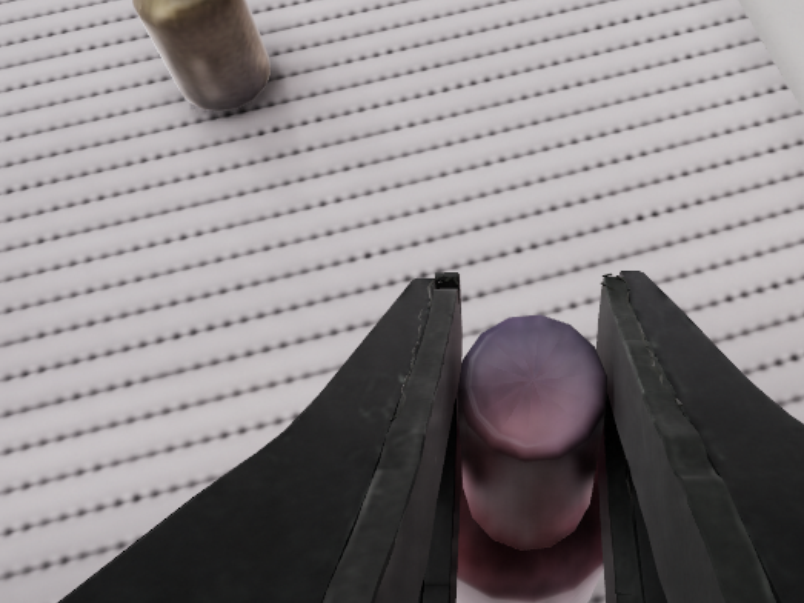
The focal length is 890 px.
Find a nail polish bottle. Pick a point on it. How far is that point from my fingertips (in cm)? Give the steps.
Where the fingertips would meet: pixel (528, 318), depth: about 10.1 cm
Nail polish bottle: pixel (197, 25), depth: about 22.3 cm
Ahead = object depth - fingertip depth = 22.3 - 10.1 = 12.2 cm
Right of the fingertips: about -8.1 cm
Down from the fingertips: about -6.4 cm
Distance = sqrt(ahead^2 + right^2 + down^2) = sqrt(12.2^2 + (-8.1)^2 + (-6.4)^2) = 16.0 cm
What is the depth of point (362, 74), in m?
0.26
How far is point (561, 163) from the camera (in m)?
0.24
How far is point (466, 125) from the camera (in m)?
0.25
